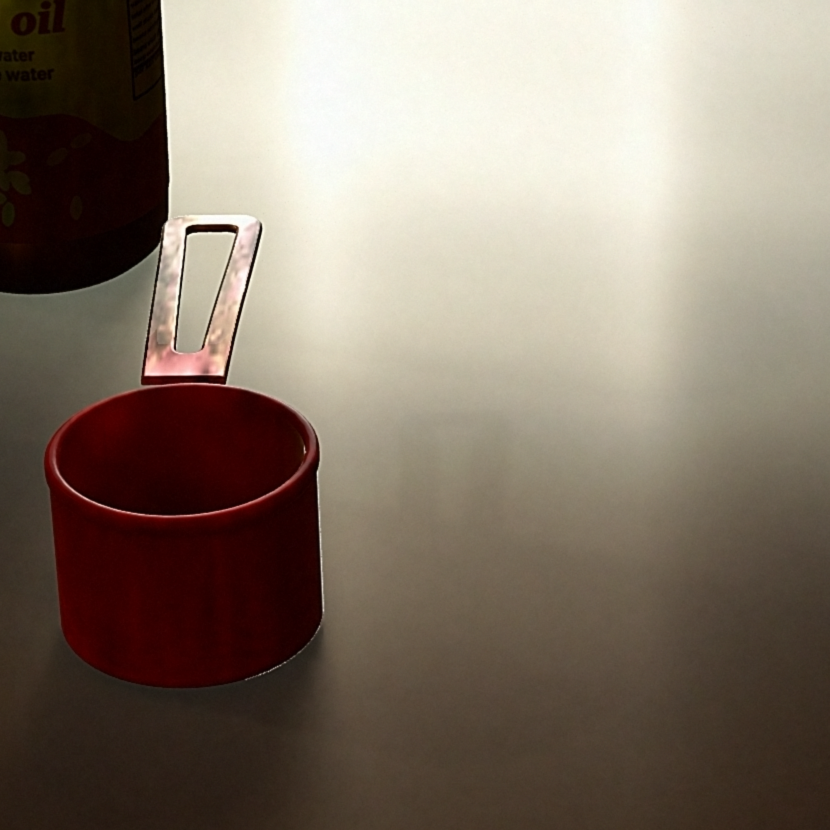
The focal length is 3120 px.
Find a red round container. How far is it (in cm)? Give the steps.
Position in the image: (179, 538)
Opposite edges: (44, 467), (317, 438)
Apparent size = sqrt((317 - 44)^2 + (467 - 438)^2) = 275 px
Actual size: about 5.0 cm
Depth = focal length * actual size / apparent size = 3120 * 5.0 / 275 = 56.7 cm
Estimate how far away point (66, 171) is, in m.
0.68
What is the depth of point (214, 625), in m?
0.56
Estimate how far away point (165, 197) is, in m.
0.71
